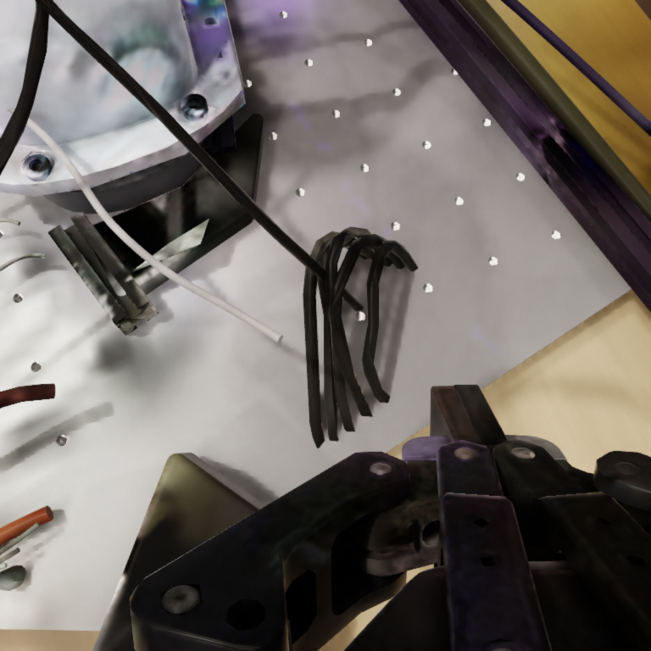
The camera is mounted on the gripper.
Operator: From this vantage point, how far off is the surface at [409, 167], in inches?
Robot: Roughly 13.4 inches.
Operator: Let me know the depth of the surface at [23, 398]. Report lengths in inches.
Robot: Roughly 9.9 inches.
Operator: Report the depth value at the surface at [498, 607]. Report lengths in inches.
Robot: Roughly 3.1 inches.
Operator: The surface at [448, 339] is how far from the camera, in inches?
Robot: Roughly 12.1 inches.
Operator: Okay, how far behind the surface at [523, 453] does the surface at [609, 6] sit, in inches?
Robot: Roughly 10.8 inches.
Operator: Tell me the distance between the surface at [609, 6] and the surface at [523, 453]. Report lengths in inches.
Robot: Roughly 15.5 inches.
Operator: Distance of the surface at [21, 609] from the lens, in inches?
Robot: Roughly 10.4 inches.
